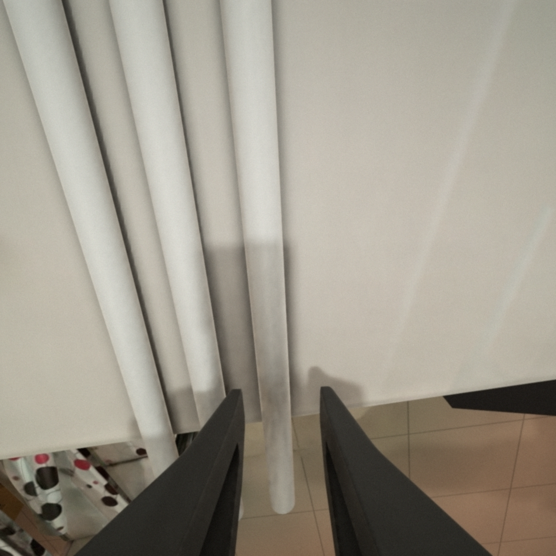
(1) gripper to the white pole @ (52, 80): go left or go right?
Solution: Left, I think.
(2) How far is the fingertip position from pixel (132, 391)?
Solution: 5.1 cm away.
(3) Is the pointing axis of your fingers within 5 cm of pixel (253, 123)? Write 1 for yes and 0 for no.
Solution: 0
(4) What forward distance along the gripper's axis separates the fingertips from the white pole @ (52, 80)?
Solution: About 0.9 cm.
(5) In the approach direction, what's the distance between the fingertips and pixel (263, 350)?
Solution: 1.0 cm from the fingertips.
